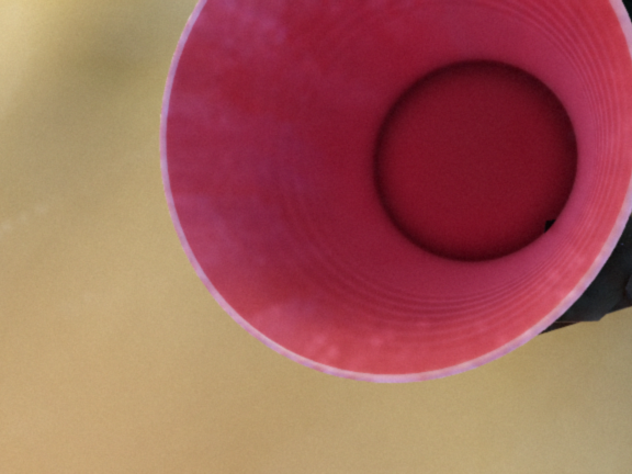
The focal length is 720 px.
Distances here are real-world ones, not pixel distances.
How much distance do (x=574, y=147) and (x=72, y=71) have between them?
1.176 feet

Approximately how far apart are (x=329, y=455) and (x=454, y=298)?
0.195m

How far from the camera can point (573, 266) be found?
11.2cm

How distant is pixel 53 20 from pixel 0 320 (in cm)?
22.9

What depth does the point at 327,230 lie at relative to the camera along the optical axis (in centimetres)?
16.7

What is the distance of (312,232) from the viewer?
16.1 cm

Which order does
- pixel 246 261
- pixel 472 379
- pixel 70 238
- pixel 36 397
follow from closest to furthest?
1. pixel 246 261
2. pixel 36 397
3. pixel 472 379
4. pixel 70 238

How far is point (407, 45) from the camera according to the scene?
0.173 metres

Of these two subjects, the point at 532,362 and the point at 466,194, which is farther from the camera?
the point at 532,362

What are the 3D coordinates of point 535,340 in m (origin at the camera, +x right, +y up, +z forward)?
(0.111, -0.052, 0.370)

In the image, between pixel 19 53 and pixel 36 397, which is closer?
pixel 36 397

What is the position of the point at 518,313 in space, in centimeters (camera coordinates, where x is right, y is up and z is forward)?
(3.2, -1.2, 11.7)

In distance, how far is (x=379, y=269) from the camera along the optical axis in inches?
6.64

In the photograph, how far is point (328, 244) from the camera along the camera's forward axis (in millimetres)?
163

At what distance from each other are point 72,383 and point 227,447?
79 millimetres

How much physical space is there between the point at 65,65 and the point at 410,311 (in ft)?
1.242

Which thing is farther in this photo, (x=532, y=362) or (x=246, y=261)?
(x=532, y=362)

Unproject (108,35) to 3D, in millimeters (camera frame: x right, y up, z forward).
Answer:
(-138, 134, 474)

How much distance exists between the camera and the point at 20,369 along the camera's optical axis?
1.100ft

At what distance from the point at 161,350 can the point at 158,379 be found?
15 mm

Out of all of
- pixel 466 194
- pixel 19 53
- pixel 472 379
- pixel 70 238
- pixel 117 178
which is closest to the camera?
pixel 466 194

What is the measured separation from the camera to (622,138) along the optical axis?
0.108 metres

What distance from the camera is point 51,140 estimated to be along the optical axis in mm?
417
